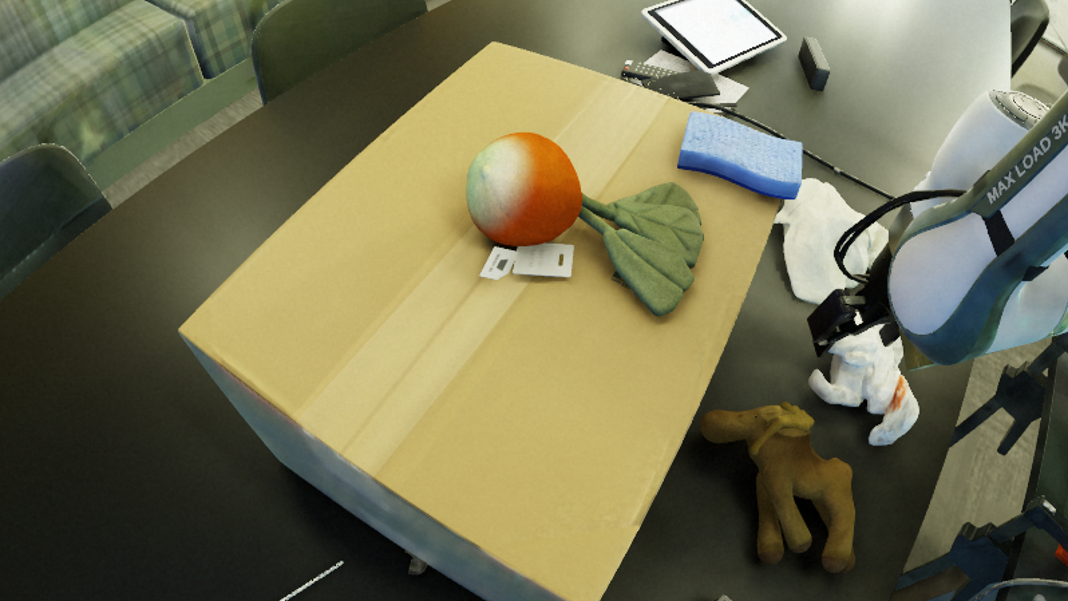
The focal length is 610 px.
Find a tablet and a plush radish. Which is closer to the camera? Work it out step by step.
Tablet: at (711, 43), depth ≈ 108.5 cm
Plush radish: at (511, 209), depth ≈ 42.9 cm
Depths: 42.9 < 108.5
Answer: plush radish
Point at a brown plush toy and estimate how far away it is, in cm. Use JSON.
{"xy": [783, 446], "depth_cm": 55.5}
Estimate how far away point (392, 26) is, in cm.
133.3
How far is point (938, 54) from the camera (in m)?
1.204
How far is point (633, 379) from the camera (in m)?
0.391
